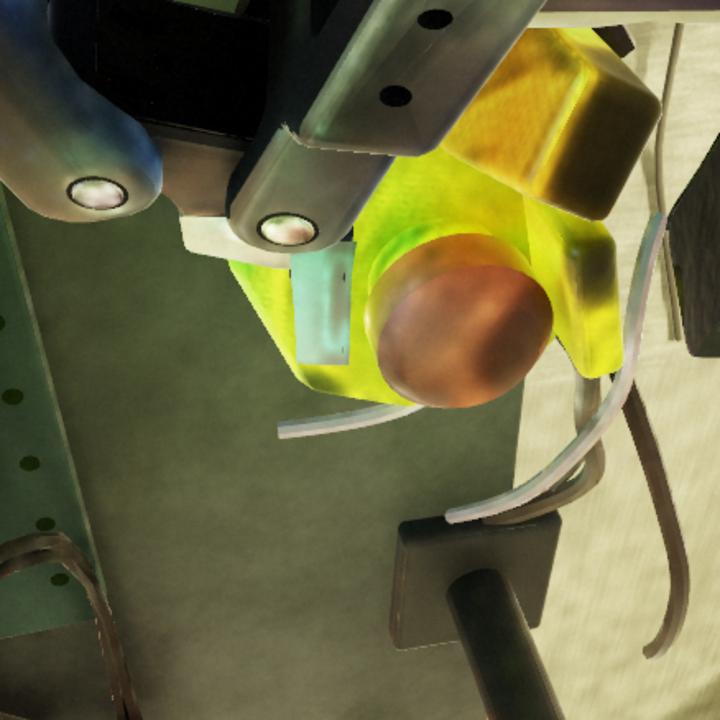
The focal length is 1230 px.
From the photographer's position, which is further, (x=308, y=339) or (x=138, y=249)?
(x=138, y=249)

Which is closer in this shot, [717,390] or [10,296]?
[10,296]

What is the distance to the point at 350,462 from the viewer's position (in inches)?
15.41

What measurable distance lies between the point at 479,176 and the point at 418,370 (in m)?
0.042

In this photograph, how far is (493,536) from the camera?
414mm

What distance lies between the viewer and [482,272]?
236 millimetres

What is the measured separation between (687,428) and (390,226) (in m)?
1.523

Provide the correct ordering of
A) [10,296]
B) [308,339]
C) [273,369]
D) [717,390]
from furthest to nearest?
[717,390] → [273,369] → [10,296] → [308,339]

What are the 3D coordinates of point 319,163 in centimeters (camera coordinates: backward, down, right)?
(-10.9, -1.8, -0.4)

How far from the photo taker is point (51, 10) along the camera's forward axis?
117 millimetres

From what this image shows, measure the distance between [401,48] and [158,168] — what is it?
0.033m

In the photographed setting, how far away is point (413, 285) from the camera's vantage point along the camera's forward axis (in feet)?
0.779

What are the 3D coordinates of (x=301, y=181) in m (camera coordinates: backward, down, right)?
(-0.112, -0.016, -0.005)

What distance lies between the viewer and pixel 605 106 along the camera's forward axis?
0.691ft

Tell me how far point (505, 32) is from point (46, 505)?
292 mm

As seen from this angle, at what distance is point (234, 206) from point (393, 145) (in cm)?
2.3

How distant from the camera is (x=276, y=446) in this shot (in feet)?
1.243

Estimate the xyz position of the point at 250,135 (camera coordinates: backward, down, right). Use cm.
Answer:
(-11.5, -2.1, -1.0)

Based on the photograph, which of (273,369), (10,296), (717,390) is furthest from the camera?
(717,390)

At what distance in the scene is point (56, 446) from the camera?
1.116 feet

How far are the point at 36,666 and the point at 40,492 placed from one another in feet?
0.326

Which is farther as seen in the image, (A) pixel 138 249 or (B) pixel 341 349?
(A) pixel 138 249

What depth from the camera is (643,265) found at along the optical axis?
1.044ft
